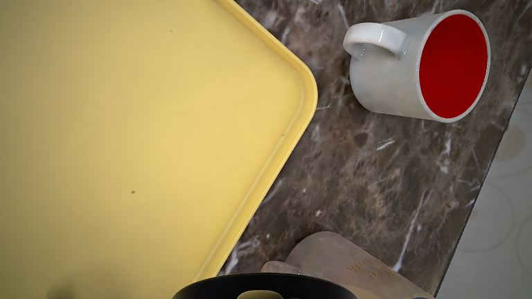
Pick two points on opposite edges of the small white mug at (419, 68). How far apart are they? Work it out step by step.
Actual size ≈ 8.1 cm
Edge pixels: (412, 18), (426, 118)
Apparent size = sqrt((426 - 412)^2 + (118 - 18)^2) = 101 px
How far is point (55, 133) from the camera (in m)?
0.223
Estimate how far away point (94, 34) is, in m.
0.221
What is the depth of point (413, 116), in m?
0.285
